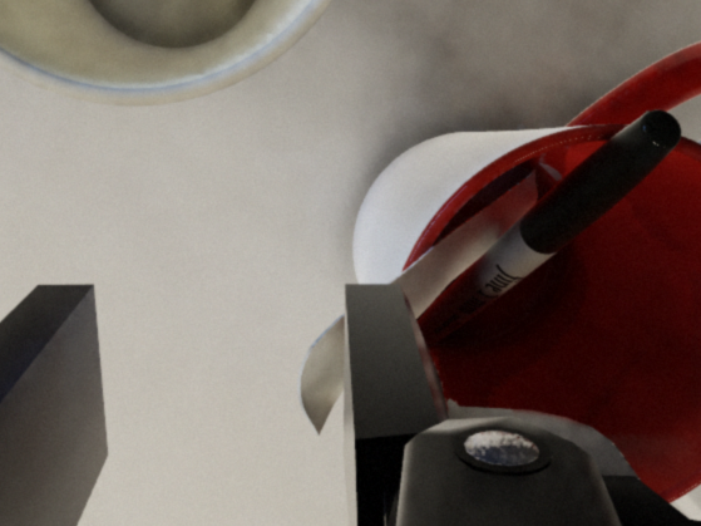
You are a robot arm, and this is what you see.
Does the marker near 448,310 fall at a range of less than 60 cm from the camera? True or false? True
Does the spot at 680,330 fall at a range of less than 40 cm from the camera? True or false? True
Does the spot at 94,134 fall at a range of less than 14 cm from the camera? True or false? False
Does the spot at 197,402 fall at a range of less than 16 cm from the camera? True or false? False
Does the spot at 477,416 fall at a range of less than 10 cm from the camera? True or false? True
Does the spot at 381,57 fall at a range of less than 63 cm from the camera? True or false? True
